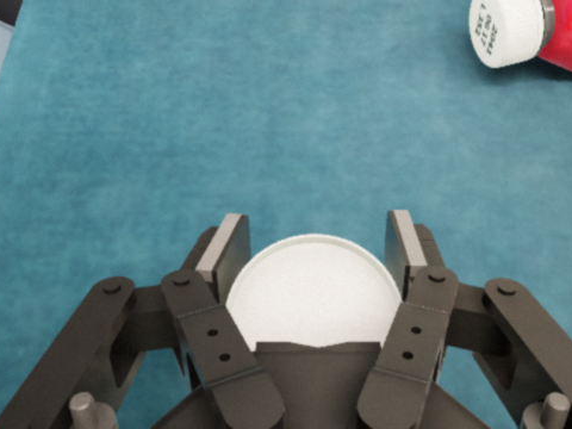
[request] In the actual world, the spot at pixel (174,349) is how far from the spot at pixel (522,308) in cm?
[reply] 9.8
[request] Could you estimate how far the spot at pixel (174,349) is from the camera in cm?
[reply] 16.4
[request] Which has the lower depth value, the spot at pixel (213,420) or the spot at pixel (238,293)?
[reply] spot at pixel (213,420)
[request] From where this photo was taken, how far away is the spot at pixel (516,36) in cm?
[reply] 26.4
